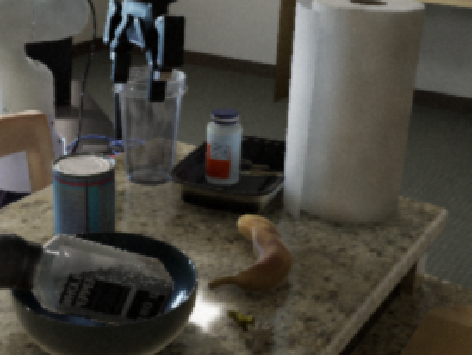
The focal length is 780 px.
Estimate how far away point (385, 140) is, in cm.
99.0
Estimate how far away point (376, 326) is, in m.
1.007
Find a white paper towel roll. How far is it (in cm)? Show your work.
Position in the image: (341, 61)
Endpoints: (289, 103), (411, 112)
Span in pixels = √((411 - 289)² + (112 - 103)²) = 122 px
Physical span ≈ 15.5 cm
Depth = focal length × physical span / span in pixels = 780 × 15.5 / 122 = 99.1 cm
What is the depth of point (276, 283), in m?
0.858
